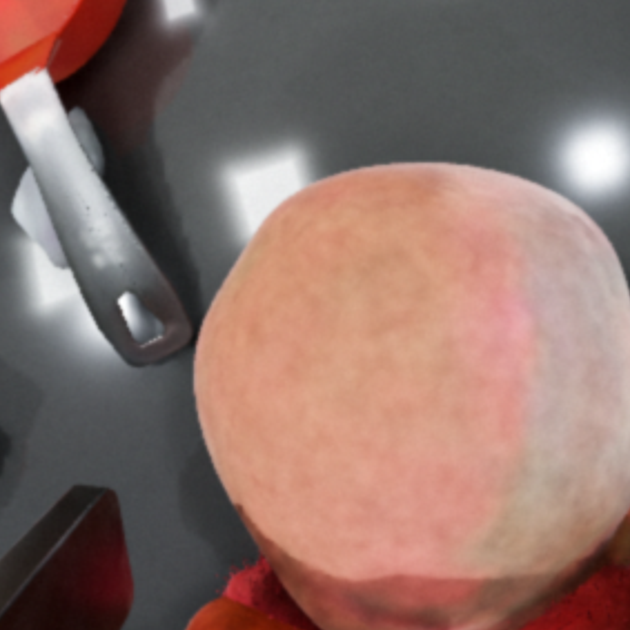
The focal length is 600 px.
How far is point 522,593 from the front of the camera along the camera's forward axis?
7.7 centimetres

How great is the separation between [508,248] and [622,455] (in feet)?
0.109

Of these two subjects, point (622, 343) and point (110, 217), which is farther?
point (110, 217)

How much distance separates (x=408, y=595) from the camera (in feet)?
0.238

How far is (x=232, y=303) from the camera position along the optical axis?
0.286ft

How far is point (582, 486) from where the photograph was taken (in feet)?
0.232

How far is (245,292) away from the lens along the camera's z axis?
8.6cm

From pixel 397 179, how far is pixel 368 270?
0.020m

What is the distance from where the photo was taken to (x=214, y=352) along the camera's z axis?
0.088 m

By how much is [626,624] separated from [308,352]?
6.9 centimetres

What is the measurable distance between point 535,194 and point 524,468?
0.044 m

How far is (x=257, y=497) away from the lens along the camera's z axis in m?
0.082

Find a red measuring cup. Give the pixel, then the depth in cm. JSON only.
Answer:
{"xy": [5, 5], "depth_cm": 14.4}

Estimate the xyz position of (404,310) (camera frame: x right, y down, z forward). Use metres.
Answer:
(0.011, -0.001, 0.073)

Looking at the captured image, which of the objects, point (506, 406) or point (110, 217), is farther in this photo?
point (110, 217)

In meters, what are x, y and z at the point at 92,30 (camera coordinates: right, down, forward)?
(-0.059, -0.071, 0.134)

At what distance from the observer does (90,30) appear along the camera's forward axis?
5.21 inches
